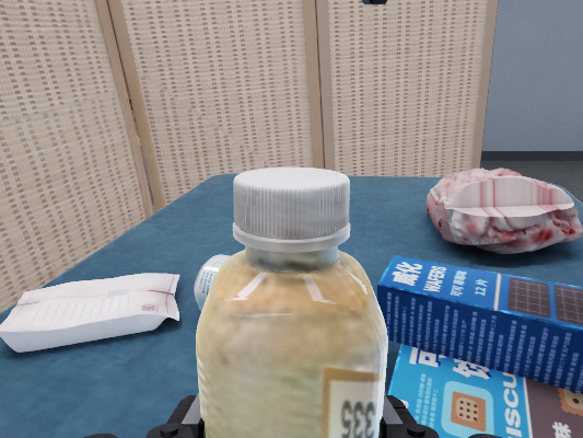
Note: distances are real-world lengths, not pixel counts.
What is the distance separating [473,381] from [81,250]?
92.3 centimetres

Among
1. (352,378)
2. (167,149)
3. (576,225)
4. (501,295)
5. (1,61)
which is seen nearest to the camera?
(352,378)

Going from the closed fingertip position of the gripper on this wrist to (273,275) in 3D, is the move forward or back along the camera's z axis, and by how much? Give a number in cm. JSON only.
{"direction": "back", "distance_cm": 3.7}

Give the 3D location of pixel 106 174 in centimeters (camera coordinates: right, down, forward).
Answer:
(-45.8, -11.0, 100.7)

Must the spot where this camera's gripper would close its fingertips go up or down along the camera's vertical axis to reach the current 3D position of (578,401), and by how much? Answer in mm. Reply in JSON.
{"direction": "down", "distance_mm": 39}

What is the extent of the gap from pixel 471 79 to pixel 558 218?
86.1cm

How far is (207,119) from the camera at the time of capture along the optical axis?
3.636 ft

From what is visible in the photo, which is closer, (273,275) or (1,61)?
(273,275)

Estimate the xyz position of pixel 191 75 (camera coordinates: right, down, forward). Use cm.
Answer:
(-25.9, -37.4, 106.0)

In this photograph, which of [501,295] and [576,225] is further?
[576,225]

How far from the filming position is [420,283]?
11.65 inches

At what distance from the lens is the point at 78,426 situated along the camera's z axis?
311 millimetres

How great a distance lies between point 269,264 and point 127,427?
266mm

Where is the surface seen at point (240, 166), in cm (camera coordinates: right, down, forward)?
(-14.8, -14.9, 117.1)

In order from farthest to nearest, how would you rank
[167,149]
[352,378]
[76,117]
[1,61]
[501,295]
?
1. [167,149]
2. [76,117]
3. [1,61]
4. [501,295]
5. [352,378]

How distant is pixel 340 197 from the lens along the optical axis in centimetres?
11.5

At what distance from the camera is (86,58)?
3.064 ft

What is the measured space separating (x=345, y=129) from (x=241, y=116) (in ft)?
0.975

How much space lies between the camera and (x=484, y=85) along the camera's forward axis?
1216 mm

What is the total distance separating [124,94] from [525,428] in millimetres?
1065

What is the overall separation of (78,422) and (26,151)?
69.2 cm

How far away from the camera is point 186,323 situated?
424mm

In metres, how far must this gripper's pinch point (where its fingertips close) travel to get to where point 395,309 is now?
0.164

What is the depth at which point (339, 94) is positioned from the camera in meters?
1.129

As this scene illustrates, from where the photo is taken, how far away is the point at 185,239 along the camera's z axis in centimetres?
62.4

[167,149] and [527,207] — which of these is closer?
[527,207]

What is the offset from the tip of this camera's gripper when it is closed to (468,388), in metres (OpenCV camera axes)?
(0.114, 0.037, 0.111)
